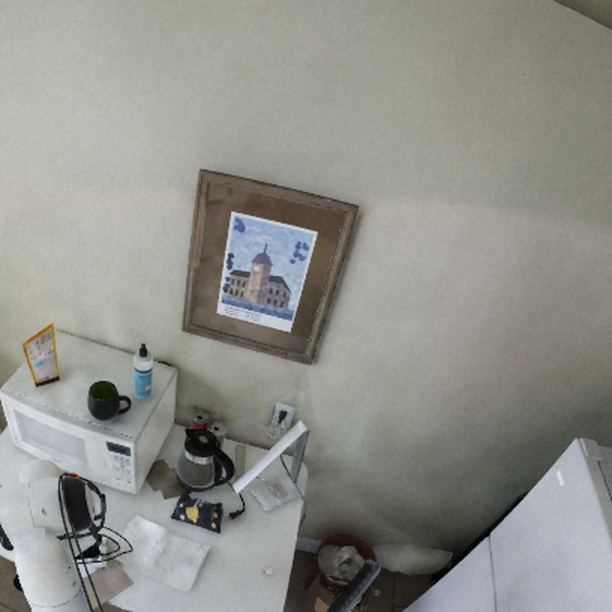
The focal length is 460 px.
distance from the desk lamp near (297, 459) to the white towel near (182, 567) is roughly 0.55 meters
The distance from the camera to the white towel near (182, 567) is 1.26 meters.
In this image, the depth of the glass electric kettle near (195, 458) is roughly 1.43 meters.
From the camera's viewpoint, the closer of the surface at (602, 536) and the desk lamp near (297, 459) is the surface at (602, 536).
